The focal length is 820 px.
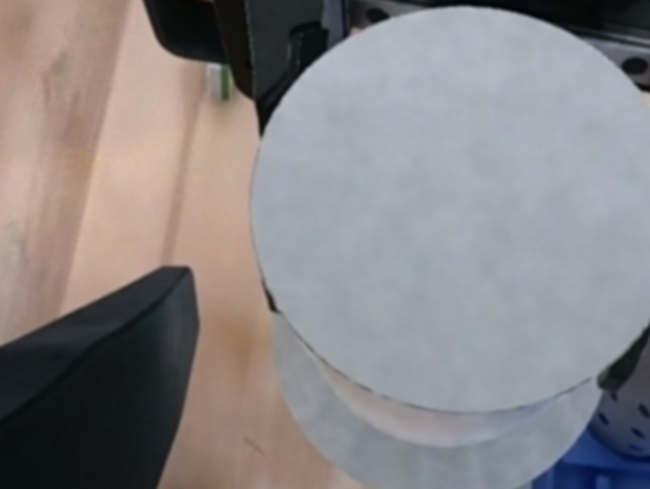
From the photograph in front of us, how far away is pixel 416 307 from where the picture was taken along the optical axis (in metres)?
0.105

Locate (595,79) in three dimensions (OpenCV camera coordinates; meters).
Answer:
(0.038, -0.023, 0.112)

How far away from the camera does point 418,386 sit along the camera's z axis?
0.335 feet

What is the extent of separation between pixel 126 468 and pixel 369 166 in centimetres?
4.9

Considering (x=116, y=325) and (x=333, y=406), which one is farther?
(x=333, y=406)

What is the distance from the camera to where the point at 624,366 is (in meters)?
0.142

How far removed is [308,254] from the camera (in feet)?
0.356

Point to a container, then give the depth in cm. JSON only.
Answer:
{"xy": [489, 166], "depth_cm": 11.0}

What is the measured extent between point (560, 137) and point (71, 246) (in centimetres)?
34.4

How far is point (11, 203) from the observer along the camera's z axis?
41.9 centimetres

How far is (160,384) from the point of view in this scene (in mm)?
99

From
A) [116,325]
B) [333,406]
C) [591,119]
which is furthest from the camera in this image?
[333,406]

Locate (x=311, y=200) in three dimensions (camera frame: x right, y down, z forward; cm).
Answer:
(-0.2, -0.6, 11.1)

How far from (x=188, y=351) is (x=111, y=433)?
0.94 inches

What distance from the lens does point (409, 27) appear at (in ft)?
0.385

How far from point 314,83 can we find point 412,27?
0.054 ft

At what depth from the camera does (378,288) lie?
0.349ft

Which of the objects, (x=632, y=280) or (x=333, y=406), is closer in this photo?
(x=632, y=280)
